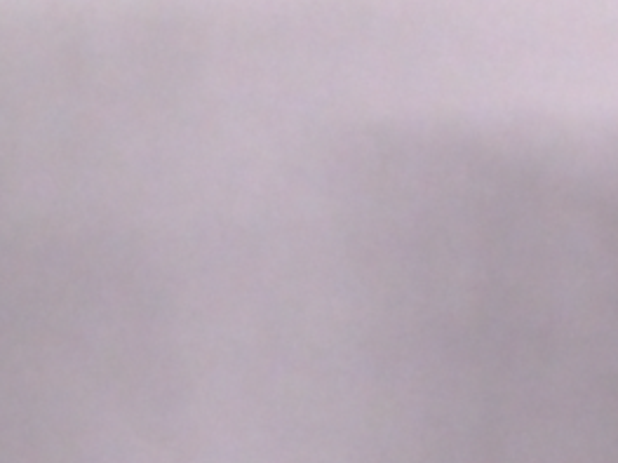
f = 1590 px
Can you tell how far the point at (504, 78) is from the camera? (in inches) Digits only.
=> 13.4
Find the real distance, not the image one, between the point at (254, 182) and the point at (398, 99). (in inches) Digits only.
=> 1.6
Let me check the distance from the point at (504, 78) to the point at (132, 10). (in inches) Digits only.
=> 3.2
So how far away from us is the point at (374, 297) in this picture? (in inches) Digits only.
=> 11.7
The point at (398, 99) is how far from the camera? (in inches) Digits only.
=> 12.8
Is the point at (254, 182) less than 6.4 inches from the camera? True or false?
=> False
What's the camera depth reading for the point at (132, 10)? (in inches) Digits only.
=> 12.1
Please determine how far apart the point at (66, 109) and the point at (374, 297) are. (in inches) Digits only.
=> 2.6
